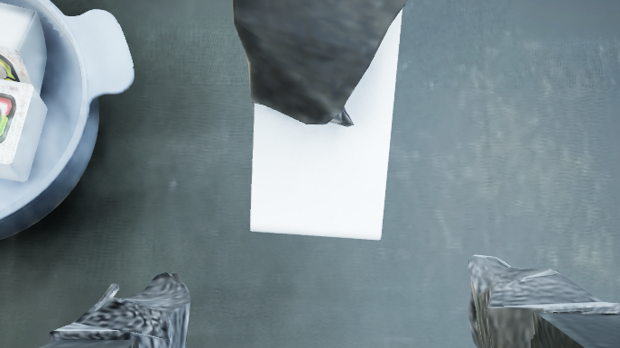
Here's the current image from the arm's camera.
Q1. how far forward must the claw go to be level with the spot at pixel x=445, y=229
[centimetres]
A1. 20.2 centimeters

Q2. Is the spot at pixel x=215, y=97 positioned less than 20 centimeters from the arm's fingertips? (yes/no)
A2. no

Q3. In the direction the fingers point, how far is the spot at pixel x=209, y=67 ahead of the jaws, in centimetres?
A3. 26.6 centimeters

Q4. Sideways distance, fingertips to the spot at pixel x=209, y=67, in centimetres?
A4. 4.1 centimeters left

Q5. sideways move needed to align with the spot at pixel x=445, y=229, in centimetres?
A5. 6.7 centimeters right

